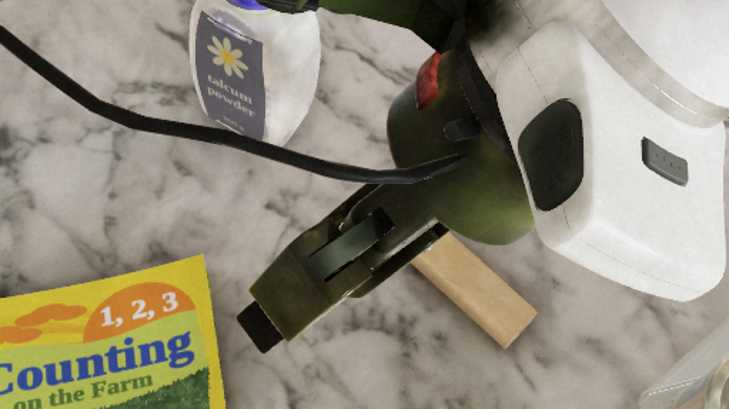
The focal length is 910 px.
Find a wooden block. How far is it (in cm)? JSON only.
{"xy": [458, 285], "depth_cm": 51.1}
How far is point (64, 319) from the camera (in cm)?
47.2
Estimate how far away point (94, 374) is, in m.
0.459
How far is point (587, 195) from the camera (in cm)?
24.7
